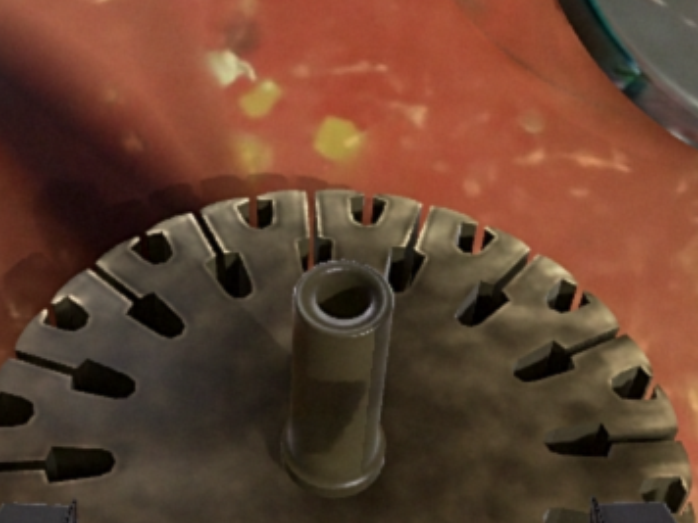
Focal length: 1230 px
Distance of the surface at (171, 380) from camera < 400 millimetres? yes
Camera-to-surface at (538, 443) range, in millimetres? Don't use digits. two hundred twenty-nine millimetres
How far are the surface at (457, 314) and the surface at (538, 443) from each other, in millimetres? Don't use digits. thirty-four millimetres
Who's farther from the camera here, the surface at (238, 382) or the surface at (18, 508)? the surface at (238, 382)
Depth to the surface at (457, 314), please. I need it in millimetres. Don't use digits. two hundred fifty millimetres
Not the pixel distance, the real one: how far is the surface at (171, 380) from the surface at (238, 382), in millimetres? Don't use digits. thirteen millimetres
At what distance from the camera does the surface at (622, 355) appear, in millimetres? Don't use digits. two hundred forty-three millimetres
